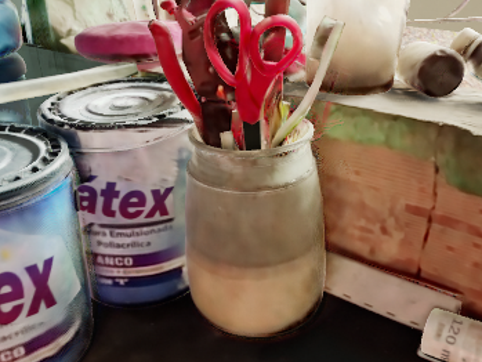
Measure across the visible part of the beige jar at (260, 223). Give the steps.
Actual size ≈ 12.5 cm
Edges: (185, 223), (324, 223)
Size in pixels = 324 − 185 = 139 px
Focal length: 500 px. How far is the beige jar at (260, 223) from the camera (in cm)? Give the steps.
Depth = focal length × actual size / size in pixels = 500 × 12.5 / 139 = 45.0 cm
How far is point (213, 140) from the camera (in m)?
0.430
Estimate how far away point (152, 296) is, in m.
0.521
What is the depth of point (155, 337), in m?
0.493
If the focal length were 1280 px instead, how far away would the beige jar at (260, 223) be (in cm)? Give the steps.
Depth = focal length × actual size / size in pixels = 1280 × 12.5 / 139 = 115.1 cm
